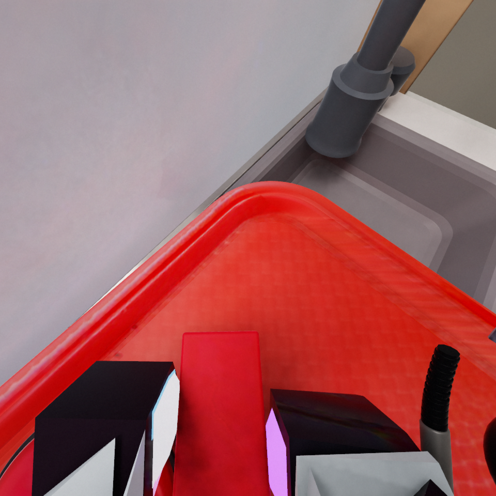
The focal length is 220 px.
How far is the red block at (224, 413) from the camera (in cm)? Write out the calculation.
True span ≈ 2.4 cm
Edges: (177, 413), (264, 413)
Span in the image = 264 - 177 = 87 px
Distance from the camera = focal length * true span / span in the image = 220 * 2.4 / 87 = 6.1 cm
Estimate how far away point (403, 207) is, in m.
0.264
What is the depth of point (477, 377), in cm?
12.6
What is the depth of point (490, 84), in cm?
108.4
